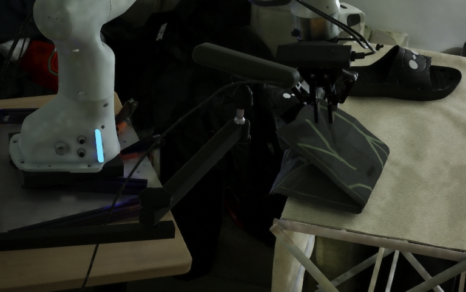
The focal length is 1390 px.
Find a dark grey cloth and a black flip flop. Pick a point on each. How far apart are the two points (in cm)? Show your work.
Dark grey cloth: pixel (317, 166), depth ≈ 251.5 cm
Black flip flop: pixel (414, 73), depth ≈ 288.6 cm
Gap in the image plane ≈ 29.0 cm
Depth gap = 288.6 - 251.5 = 37.1 cm
Total distance = sqrt(gap in the image plane^2 + depth gap^2) = sqrt(29.0^2 + 37.1^2) = 47.1 cm
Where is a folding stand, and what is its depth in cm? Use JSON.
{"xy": [325, 286], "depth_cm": 252.2}
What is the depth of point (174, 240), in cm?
269.1
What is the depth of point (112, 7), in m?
2.662
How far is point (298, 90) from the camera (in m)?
2.564
